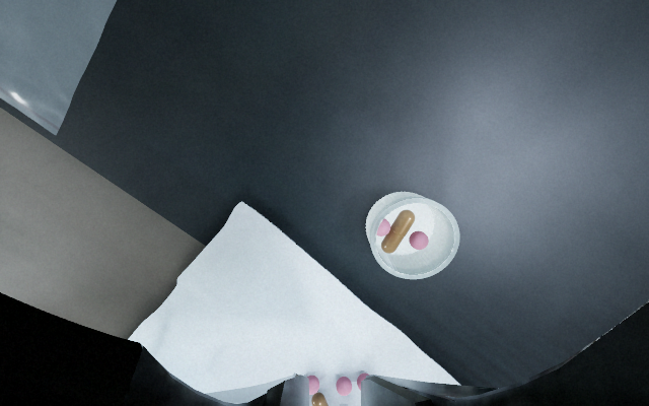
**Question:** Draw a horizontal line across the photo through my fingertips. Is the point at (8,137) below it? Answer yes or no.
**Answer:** No.

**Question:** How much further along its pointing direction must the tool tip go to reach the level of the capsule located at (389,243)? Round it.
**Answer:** Approximately 3 centimeters.

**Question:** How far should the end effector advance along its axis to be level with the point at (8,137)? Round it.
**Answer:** Approximately 5 centimeters.

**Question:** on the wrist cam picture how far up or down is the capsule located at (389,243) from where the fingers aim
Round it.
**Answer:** 3 centimeters up.

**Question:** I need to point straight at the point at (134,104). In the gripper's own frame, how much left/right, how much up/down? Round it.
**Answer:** 9 centimeters left and 9 centimeters up.

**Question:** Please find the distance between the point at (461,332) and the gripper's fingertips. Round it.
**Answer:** Approximately 8 centimeters.

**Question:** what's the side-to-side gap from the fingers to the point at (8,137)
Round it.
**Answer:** 15 centimeters left.

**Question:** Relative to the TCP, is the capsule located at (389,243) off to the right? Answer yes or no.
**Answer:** Yes.

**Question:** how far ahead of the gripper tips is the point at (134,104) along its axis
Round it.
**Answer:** Approximately 5 centimeters.

